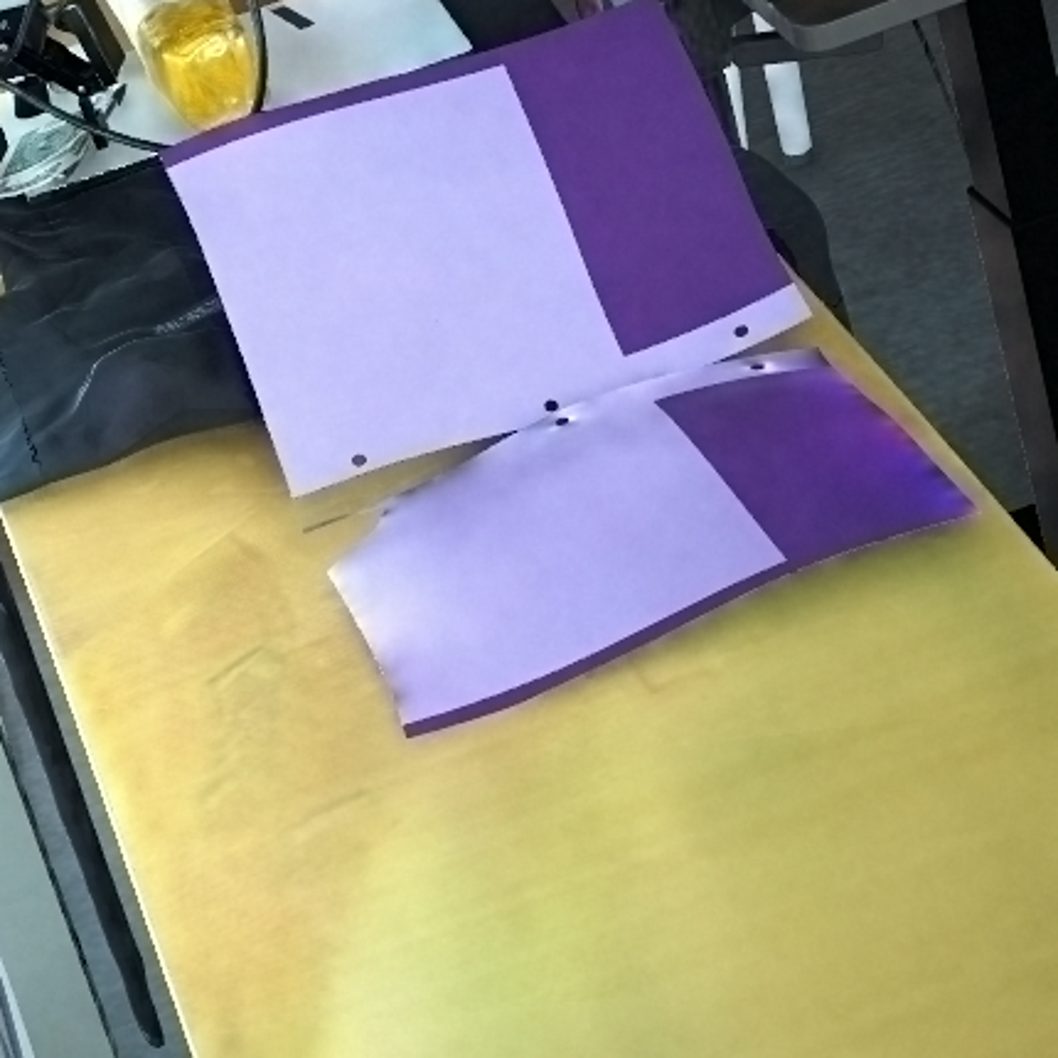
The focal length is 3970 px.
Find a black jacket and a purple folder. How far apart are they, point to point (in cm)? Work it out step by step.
Black jacket: pixel (129, 298), depth ≈ 233.1 cm
Purple folder: pixel (407, 289), depth ≈ 213.7 cm
Difference across the image ≈ 14.9 cm
Depth difference = 233.1 − 213.7 = 19.4 cm
Total distance = √(difference across the image² + depth difference²) = √(14.9² + 19.4²) = 24.5 cm
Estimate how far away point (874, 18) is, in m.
2.209
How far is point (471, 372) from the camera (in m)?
2.106
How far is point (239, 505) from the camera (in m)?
2.127
